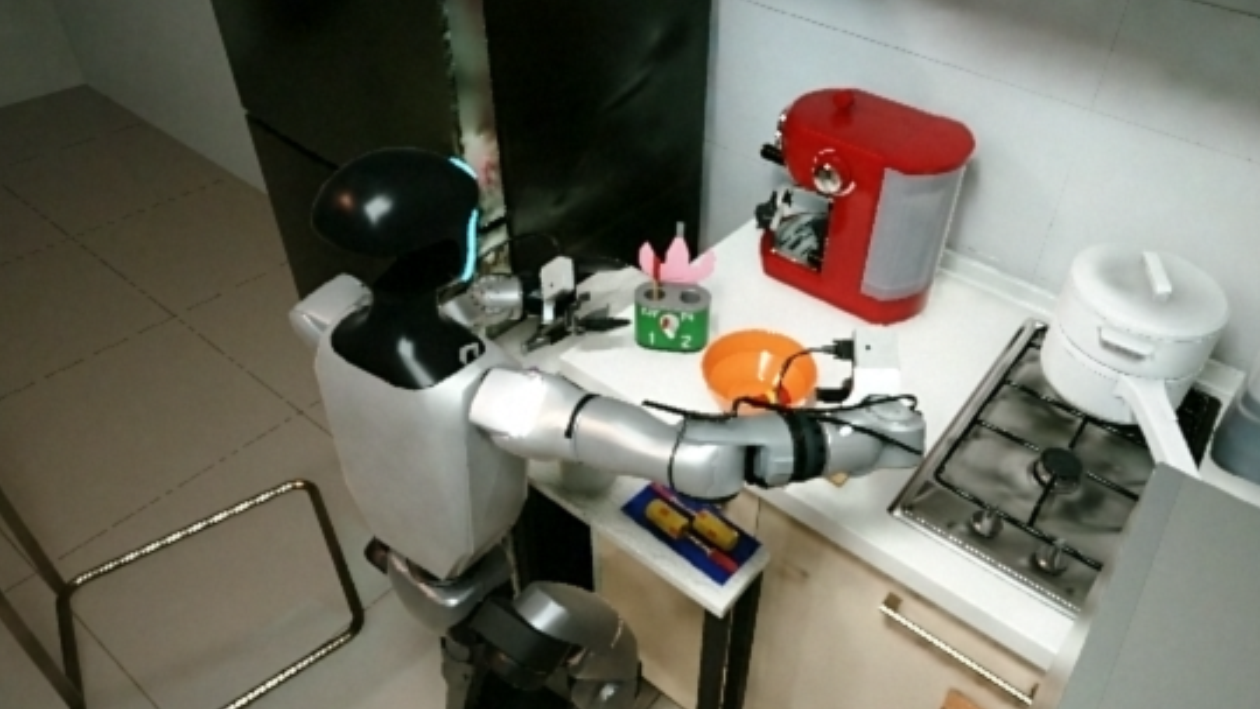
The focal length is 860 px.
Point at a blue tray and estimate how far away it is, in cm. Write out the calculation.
Position in the image: (640, 504)
Edges: (640, 489), (741, 565)
Apparent span = sqrt((741 - 640)^2 + (565 - 489)^2) = 126 px
Actual span ≈ 17.0 cm
Distance = focal length * actual span / apparent span = 860 * 17.0 / 126 = 116.0 cm
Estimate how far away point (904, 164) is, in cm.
115.9
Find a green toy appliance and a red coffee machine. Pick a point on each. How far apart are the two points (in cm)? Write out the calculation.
Green toy appliance: pixel (675, 299), depth ≈ 120.7 cm
Red coffee machine: pixel (852, 157), depth ≈ 119.9 cm
Gap across the image ≈ 31.6 cm
Depth gap = 120.7 - 119.9 = 0.8 cm
Distance = sqrt(gap across the image^2 + depth gap^2) = sqrt(31.6^2 + 0.8^2) = 31.6 cm
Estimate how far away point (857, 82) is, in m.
1.405
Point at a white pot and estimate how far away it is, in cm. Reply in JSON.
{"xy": [1090, 360], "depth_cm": 108.6}
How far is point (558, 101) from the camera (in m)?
1.199
